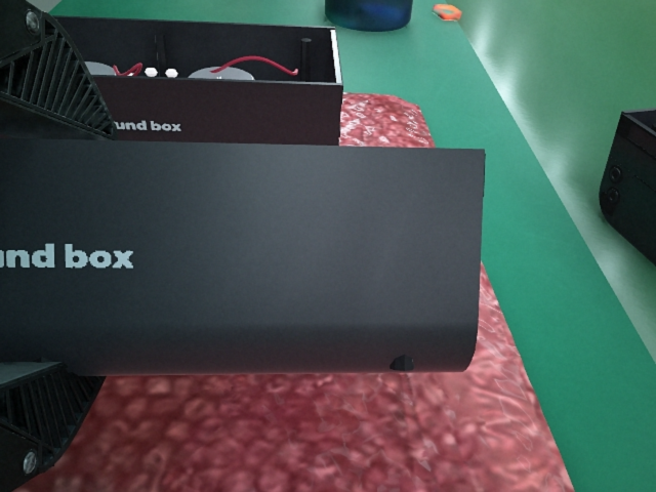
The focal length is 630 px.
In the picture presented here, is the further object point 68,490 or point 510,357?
point 510,357

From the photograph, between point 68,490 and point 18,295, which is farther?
point 68,490

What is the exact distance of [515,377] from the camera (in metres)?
0.254

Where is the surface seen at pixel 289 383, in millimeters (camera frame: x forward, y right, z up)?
(243, -15, -53)

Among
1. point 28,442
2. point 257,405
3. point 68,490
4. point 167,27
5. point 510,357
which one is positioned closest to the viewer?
point 28,442

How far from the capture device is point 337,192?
0.155 m

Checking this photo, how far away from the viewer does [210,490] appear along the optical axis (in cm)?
20.6

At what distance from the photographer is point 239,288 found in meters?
0.155

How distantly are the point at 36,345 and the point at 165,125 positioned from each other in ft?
0.684

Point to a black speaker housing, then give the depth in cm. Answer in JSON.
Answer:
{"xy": [260, 262], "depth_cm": 15.5}

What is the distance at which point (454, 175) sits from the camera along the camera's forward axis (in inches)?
6.20

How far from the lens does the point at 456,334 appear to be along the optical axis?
16.2 centimetres

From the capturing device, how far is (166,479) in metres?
0.208

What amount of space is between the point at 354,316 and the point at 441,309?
0.022 metres

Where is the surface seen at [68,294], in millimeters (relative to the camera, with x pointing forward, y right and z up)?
(152, -63, -12)

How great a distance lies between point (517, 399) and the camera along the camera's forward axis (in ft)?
0.802

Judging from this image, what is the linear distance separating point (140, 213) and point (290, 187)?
3.7 centimetres
